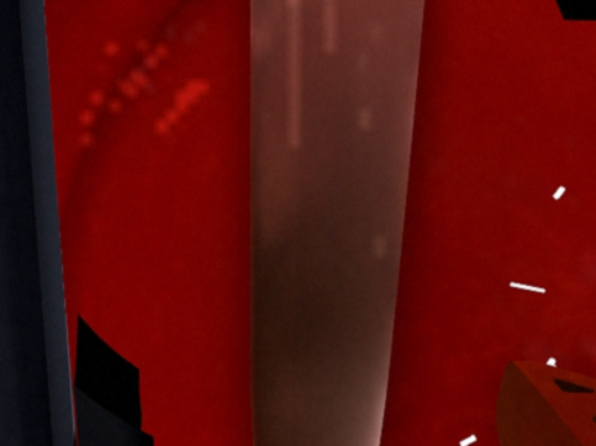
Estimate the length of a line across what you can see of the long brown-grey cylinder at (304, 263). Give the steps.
Real size ≈ 2.8 cm
Edge pixels: (250, 263), (399, 263)
Size in the image = 399 - 250 = 149 px
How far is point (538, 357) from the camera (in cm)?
13.6
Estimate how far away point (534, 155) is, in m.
0.127
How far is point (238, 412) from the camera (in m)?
0.148
